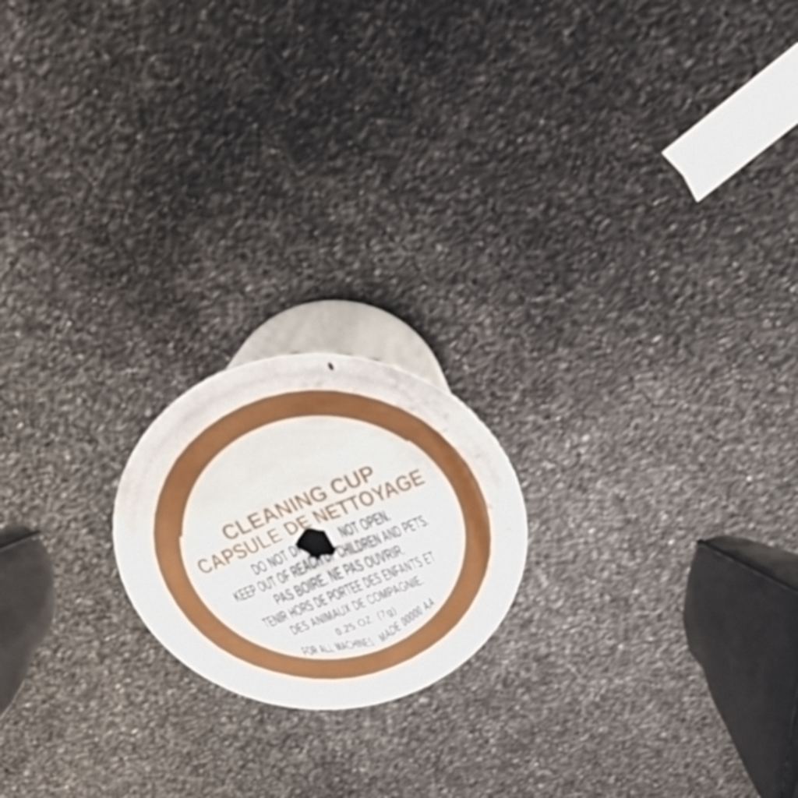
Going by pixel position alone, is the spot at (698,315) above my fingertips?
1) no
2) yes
2
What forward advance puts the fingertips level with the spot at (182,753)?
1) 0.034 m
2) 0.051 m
2
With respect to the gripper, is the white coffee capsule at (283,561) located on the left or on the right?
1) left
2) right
1
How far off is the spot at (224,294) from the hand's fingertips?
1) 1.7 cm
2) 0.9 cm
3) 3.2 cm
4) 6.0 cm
4
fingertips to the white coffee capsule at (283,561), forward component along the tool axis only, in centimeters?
0.9 cm
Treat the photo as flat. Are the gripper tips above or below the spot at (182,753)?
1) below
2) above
2
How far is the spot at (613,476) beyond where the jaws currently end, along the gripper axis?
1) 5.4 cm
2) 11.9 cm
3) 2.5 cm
1
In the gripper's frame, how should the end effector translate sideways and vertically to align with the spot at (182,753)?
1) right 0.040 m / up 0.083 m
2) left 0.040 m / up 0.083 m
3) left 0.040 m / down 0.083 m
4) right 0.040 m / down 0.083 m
3
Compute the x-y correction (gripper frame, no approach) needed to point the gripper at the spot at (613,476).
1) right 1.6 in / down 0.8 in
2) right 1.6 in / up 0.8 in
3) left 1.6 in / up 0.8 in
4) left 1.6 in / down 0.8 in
1
